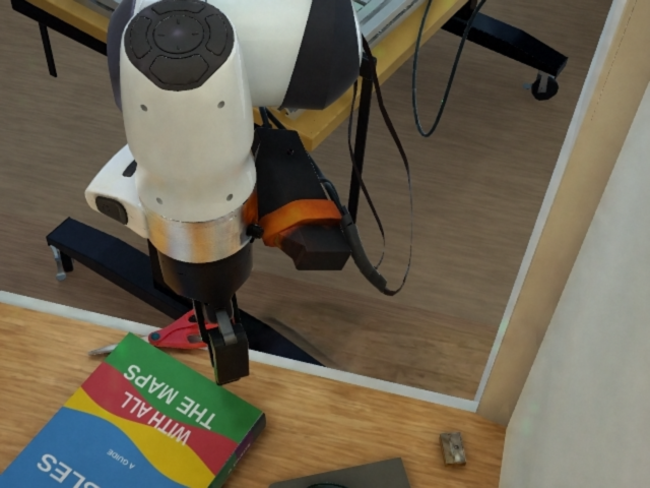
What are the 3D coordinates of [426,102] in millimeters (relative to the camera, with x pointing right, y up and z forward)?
(254, 356, 2311)

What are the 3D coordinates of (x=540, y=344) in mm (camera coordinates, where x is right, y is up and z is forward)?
(184, -86, 786)

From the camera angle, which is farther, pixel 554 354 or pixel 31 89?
pixel 31 89

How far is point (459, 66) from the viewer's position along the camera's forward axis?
2.410m

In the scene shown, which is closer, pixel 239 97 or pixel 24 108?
pixel 239 97

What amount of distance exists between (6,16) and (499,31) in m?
1.287

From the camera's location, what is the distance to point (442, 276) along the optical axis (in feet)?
6.407

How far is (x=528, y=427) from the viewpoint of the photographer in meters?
0.746

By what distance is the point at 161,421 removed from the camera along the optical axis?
2.752ft

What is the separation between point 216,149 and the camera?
59.9cm

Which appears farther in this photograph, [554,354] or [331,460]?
[331,460]

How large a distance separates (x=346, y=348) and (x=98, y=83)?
3.196 ft

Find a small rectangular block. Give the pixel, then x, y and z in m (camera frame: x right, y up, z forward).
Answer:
(455, 446), at (0.123, -0.191, 0.865)

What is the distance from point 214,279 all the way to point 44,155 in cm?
153.6

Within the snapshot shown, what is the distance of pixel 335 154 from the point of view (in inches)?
85.54

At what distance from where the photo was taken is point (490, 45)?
2.280 m

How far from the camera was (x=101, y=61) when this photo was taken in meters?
2.341

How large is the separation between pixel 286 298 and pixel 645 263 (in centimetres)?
144.9
